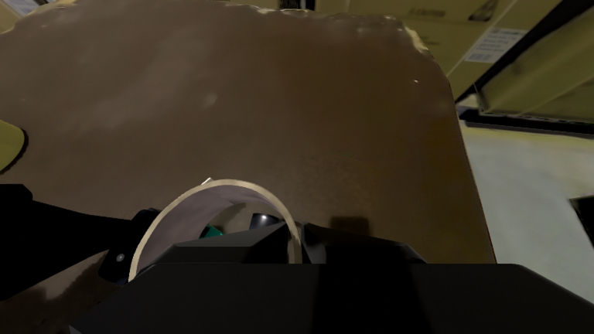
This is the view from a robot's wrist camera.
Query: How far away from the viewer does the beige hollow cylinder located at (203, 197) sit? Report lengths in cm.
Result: 11 cm
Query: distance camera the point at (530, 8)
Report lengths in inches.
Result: 24 in
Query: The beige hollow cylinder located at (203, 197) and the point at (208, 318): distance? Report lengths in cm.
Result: 10 cm
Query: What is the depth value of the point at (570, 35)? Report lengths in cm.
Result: 70 cm
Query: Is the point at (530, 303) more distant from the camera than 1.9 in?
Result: no
